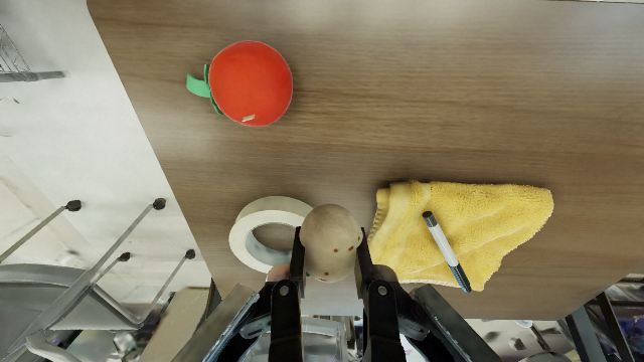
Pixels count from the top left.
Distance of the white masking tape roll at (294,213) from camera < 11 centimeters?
no
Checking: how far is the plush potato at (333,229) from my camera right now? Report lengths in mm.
The depth is 106 millimeters.
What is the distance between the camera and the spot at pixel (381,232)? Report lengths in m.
About 0.229 meters.
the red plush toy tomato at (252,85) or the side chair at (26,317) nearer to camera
It's the red plush toy tomato.
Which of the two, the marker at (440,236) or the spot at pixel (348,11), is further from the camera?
The marker at (440,236) is further away.
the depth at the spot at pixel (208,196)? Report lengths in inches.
I'd estimate 8.7 inches.
